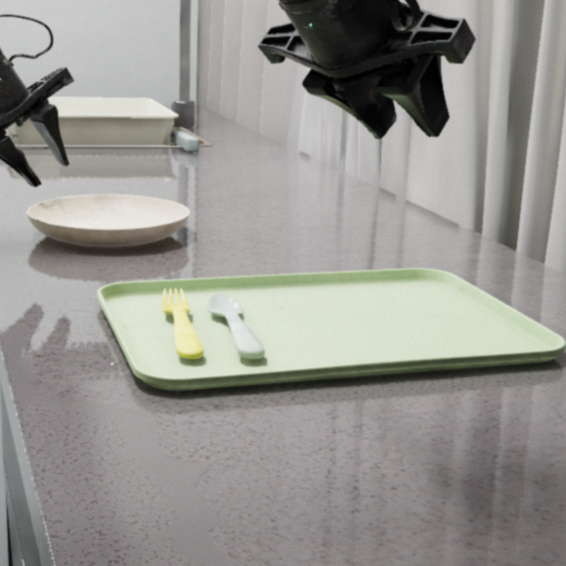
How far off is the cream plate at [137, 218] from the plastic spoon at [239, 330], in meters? 0.476
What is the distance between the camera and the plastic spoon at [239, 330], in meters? 0.889
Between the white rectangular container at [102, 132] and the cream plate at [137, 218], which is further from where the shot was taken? white rectangular container
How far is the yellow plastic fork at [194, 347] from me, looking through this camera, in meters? 0.851
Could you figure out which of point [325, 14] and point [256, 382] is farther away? point [256, 382]
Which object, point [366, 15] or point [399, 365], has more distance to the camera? point [399, 365]
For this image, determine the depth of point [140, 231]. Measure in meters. 1.175
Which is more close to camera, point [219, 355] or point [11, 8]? point [219, 355]
